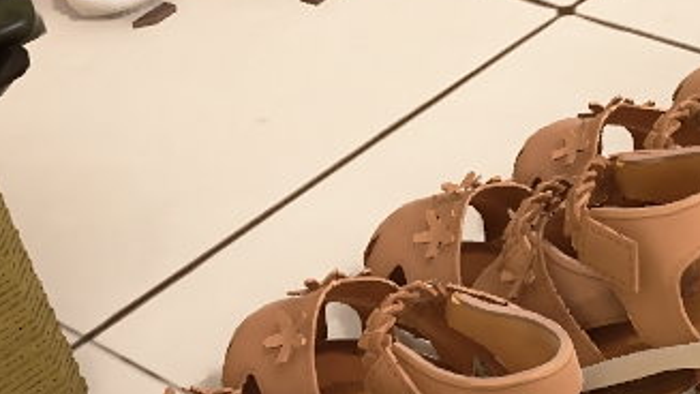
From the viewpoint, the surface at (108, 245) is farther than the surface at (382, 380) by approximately 19.0 cm.
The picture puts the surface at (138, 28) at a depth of 96.0 cm.
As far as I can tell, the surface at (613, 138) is 81.5 cm from the camera.
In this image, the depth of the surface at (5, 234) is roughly 69.8 cm.
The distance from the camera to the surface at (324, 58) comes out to 90.8 cm.
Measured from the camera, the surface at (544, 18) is 91.1 cm away.
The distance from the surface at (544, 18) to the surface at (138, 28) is 20.6 cm.
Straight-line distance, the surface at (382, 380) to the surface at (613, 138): 24.2 cm.
